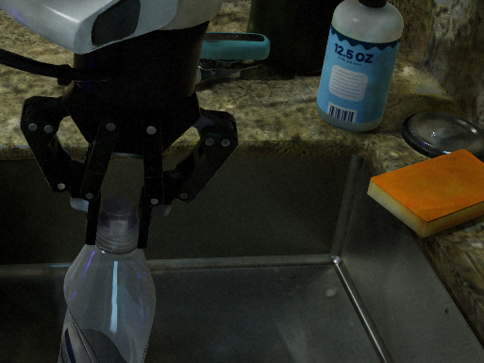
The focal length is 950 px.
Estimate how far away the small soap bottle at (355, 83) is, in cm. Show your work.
Actual size ~ 12.7 cm
Endpoints: (346, 130), (370, 7)
Size in pixels = sqrt((370 - 346)**2 + (130 - 7)**2) = 125 px
Depth = focal length * actual size / size in pixels = 950 * 12.7 / 125 = 96.5 cm
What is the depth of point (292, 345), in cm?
90.3
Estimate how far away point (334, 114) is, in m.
0.942
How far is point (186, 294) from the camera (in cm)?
95.2
